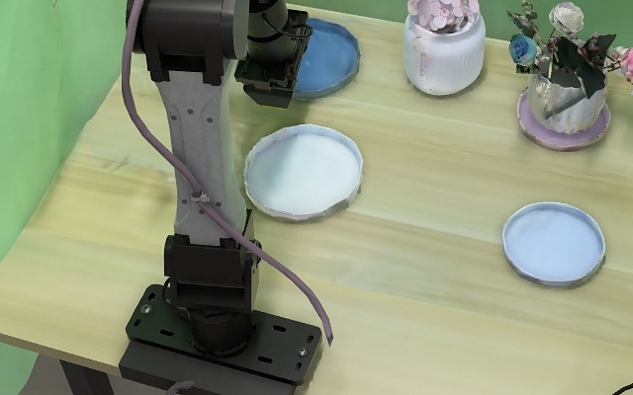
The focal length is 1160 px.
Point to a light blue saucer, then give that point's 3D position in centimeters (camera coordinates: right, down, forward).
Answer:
(578,253), at (28.8, 6.2, 127.5)

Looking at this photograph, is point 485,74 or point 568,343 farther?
point 485,74

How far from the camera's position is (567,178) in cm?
135.1

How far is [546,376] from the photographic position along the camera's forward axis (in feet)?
3.864

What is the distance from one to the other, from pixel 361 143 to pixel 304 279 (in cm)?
21.5

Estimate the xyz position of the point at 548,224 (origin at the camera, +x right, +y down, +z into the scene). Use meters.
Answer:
(0.261, 0.031, 1.304)

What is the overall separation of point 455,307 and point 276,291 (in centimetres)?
19.5

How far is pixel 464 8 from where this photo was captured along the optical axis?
1.424m

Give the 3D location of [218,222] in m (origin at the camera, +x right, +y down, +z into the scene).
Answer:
(-0.090, 0.023, 1.062)

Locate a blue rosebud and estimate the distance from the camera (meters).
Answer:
[520, 45], 1.280 meters

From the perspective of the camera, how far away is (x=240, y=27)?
96.8 cm

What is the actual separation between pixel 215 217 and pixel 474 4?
0.488m

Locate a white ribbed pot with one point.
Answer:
[428, 37]

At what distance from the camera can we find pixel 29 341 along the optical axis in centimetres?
124.0

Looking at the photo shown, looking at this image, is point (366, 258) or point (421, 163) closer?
point (366, 258)

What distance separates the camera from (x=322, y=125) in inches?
56.20

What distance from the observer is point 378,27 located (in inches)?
60.73

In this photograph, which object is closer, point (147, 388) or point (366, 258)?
point (366, 258)

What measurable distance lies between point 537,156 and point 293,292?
0.345 metres

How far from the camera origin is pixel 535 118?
141.3 centimetres
